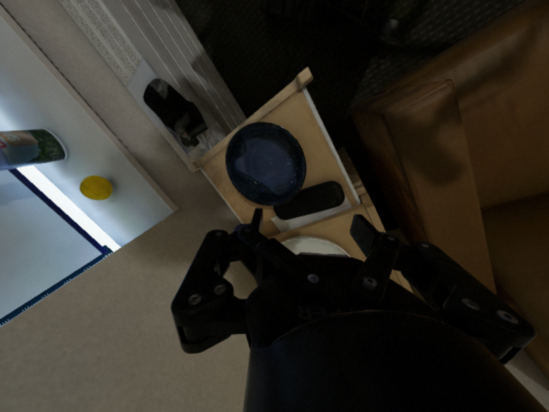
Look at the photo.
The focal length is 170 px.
In camera coordinates, the black oblong case at (322,196) has a depth of 400 millimeters.
Depth-wise, the spot at pixel (388,30) exceeds the dark round dish at (264,161) by 259 millimeters.
The 3D distance between the spray bottle at (32,153) and the black oblong case at (322,196) comes to 730 millimeters.
The estimated depth of the spray bottle at (32,153) from the camera is 425 millimeters.
